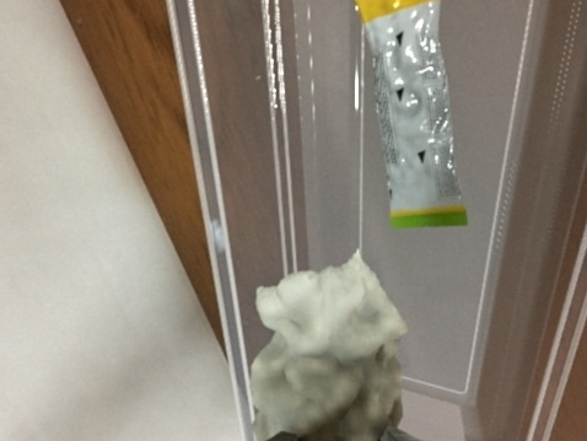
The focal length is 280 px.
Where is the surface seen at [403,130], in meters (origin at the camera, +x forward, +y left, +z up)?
(0.143, -0.061, 0.048)

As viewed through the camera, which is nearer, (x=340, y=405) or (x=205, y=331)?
(x=340, y=405)

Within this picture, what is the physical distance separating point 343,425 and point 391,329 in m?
0.023

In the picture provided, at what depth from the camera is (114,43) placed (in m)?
0.257

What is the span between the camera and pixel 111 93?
277 millimetres

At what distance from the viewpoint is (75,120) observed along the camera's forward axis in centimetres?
25.9

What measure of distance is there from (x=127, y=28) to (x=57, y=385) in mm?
266

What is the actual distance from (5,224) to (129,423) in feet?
0.548

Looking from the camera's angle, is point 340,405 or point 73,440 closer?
point 340,405

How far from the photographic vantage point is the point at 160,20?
228 millimetres

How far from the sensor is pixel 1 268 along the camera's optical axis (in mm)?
203

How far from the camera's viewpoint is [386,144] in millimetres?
152

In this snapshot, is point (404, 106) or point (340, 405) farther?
point (404, 106)

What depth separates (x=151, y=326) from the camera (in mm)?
263

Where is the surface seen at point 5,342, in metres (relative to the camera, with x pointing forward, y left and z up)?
(0.196, 0.170, -0.075)

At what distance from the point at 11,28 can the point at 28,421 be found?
273mm

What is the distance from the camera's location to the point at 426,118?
0.135 m
